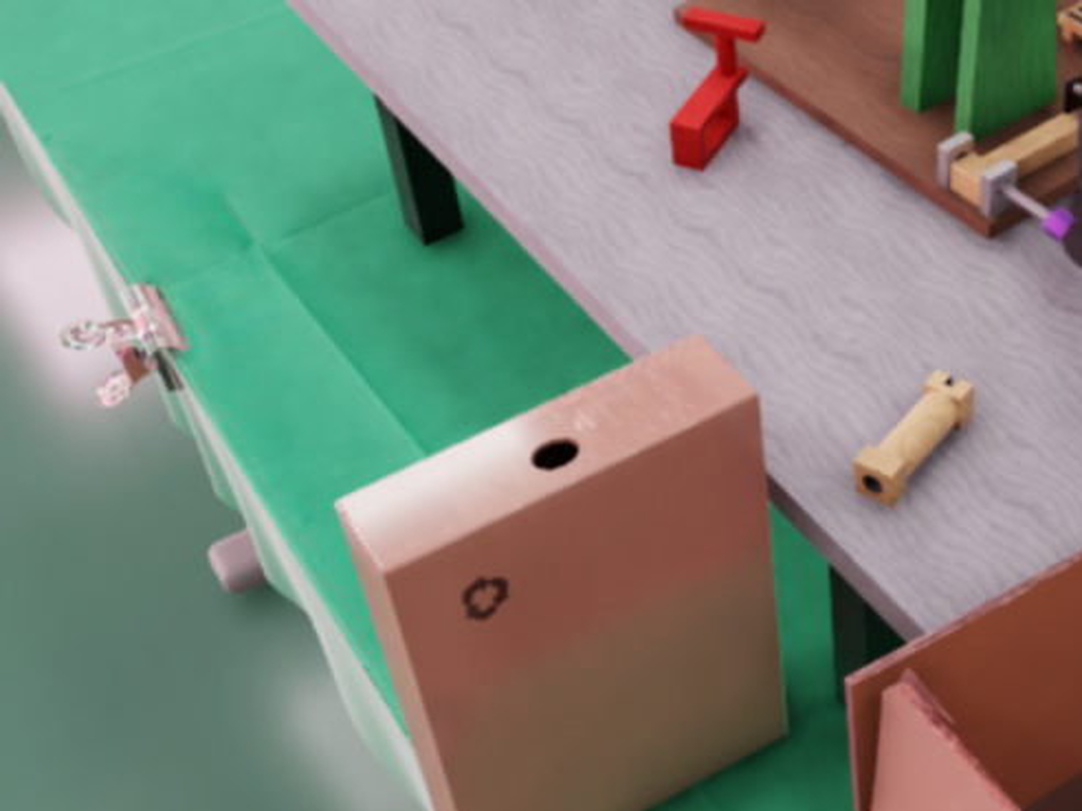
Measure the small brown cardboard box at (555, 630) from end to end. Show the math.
Real size ≈ 18.3 cm
Opposite edges: (399, 703), (769, 531)
Size in the image = √((769 − 399)² + (703 − 531)²) = 408 px
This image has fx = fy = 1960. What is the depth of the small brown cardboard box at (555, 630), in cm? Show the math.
Distance = focal length × real size ÷ size in the image = 1960 × 18.3 ÷ 408 = 87.9 cm
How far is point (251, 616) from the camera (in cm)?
199.9
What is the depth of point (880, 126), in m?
1.057
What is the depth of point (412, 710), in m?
0.885
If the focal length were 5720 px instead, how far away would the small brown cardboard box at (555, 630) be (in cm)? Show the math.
Distance = focal length × real size ÷ size in the image = 5720 × 18.3 ÷ 408 = 256.6 cm
